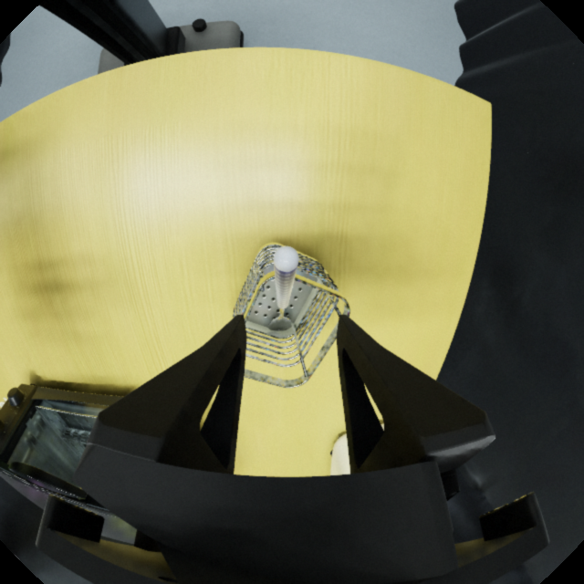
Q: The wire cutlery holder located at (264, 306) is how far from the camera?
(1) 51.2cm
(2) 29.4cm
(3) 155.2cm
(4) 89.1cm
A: (2)
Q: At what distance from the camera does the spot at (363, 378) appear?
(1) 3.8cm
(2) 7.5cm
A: (2)
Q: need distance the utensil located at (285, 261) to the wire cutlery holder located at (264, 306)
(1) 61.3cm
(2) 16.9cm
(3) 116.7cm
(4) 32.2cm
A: (2)
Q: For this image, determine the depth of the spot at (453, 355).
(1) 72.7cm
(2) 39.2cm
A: (1)
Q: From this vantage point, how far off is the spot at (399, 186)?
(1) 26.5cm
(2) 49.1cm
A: (1)
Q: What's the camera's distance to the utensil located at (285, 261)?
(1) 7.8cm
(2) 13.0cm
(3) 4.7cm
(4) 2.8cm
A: (2)
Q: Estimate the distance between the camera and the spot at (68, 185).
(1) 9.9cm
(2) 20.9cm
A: (2)
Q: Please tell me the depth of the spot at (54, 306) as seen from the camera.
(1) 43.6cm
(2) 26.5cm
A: (2)
